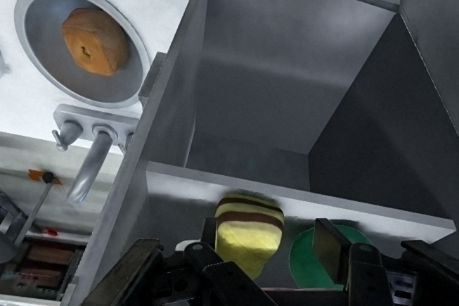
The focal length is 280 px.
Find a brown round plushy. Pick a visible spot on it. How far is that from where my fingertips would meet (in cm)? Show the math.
Where the fingertips would meet: pixel (263, 229), depth ≈ 17.4 cm
Brown round plushy: pixel (88, 39), depth ≈ 35.2 cm
Ahead = object depth - fingertip depth = 35.2 - 17.4 = 17.8 cm
Right of the fingertips ≈ -19.6 cm
Down from the fingertips ≈ -21.5 cm
Total distance = sqrt(ahead^2 + right^2 + down^2) = sqrt(17.8^2 + (-19.6)^2 + (-21.5)^2) = 34.1 cm
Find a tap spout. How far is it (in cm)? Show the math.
Position in the image: (81, 181)
Opposite edges: (72, 203), (108, 133)
Apparent size = sqrt((108 - 72)^2 + (203 - 133)^2) = 79 px
Physical size ≈ 9.8 cm
Depth = focal length * physical size / apparent size = 280 * 9.8 / 79 = 34.7 cm
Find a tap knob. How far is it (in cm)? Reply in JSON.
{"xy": [66, 139], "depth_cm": 43.2}
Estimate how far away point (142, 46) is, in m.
0.345
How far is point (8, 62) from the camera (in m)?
0.387
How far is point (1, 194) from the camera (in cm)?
163.1
